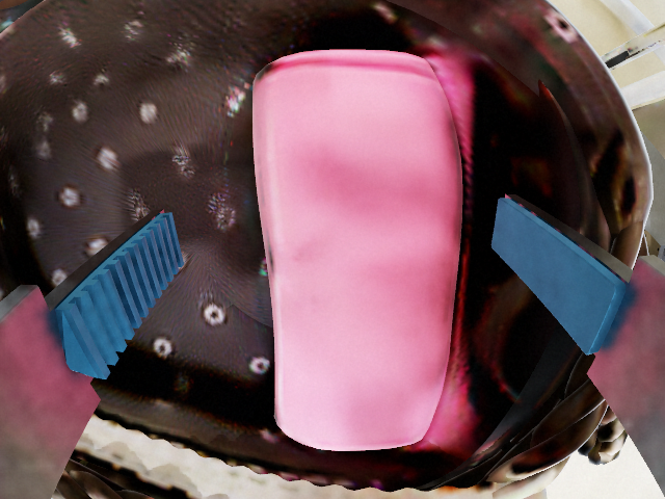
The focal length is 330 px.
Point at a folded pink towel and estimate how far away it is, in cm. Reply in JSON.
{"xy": [323, 211], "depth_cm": 10.0}
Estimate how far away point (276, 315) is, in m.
0.12
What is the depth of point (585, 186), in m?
0.07
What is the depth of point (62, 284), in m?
0.05
